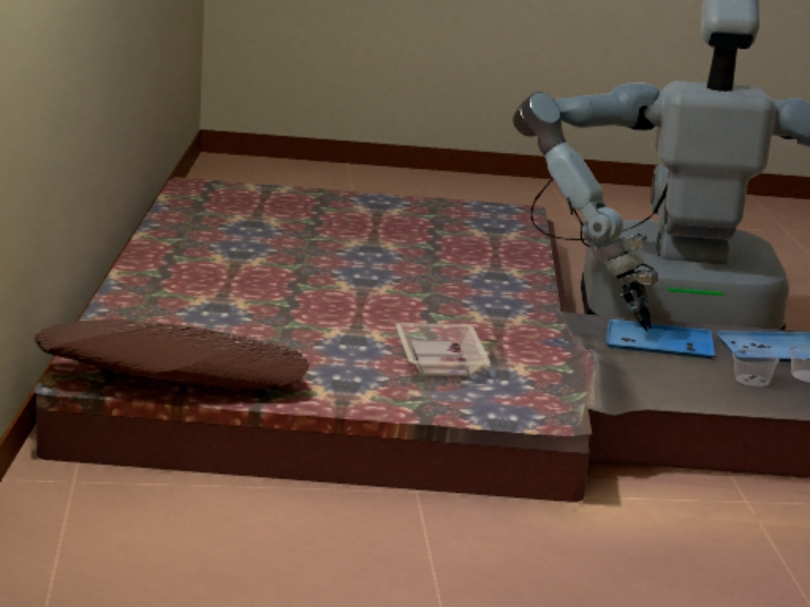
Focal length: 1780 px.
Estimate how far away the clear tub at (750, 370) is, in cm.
453.9
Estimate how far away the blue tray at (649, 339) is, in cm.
474.1
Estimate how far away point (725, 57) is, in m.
4.875
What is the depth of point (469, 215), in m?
5.846
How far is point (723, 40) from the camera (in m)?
4.819
